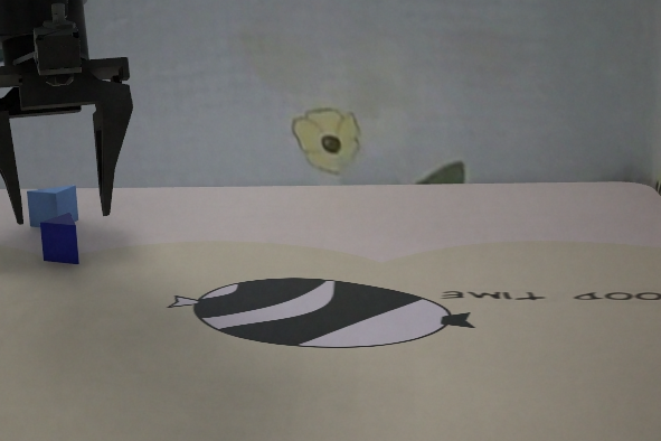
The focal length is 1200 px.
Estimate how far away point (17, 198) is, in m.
0.789
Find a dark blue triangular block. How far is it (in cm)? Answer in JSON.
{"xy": [53, 231], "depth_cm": 81.1}
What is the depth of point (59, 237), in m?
0.810
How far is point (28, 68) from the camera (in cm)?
77.1
